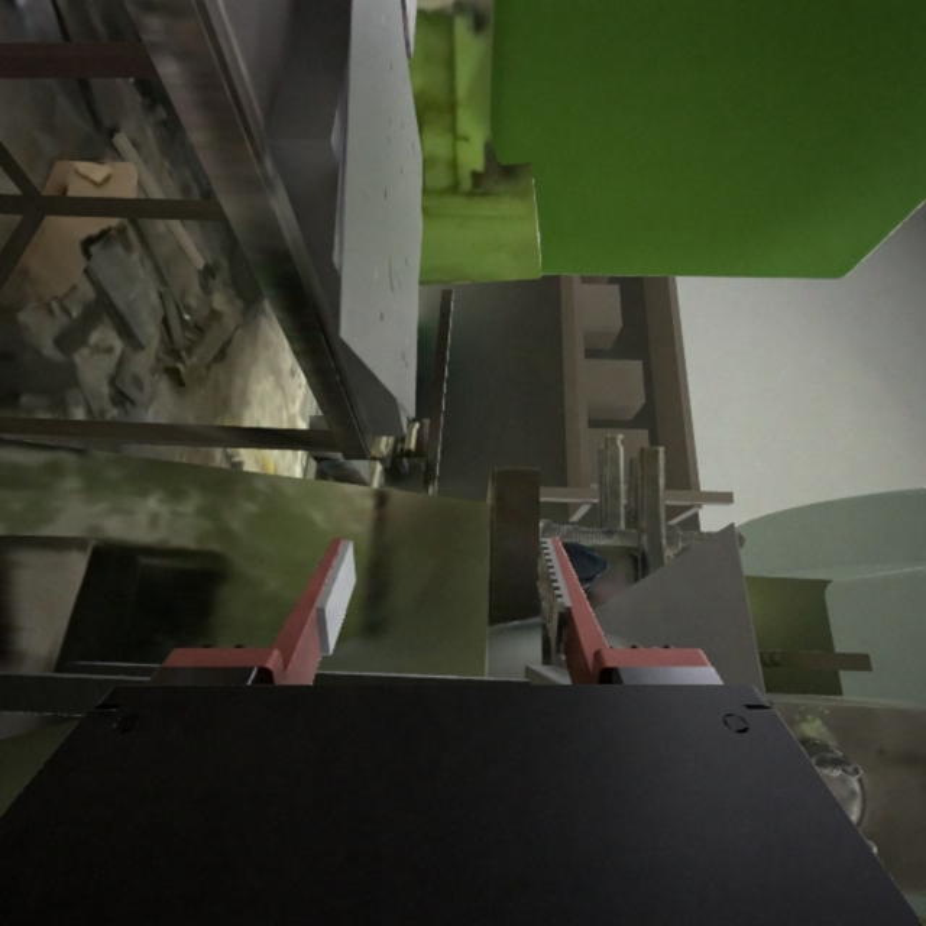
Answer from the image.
1. Determine the displacement, expressed in the gripper frame, that brings the fingertips to the grey metal plate @ (x=375, y=90). Tell me briefly.
41 mm to the left, 191 mm up and 169 mm forward.
2. The metal bar @ (x=651, y=472) is on the left or the right of the end effector? Tell me briefly.
Right, I think.
3. Determine how far the end effector tips are from the spot at pixel (x=368, y=387). Tell me briefly.
233 mm, roughly.
4. Tell me if the spot at pixel (x=693, y=553) is further right than the fingers. Yes or no?
yes
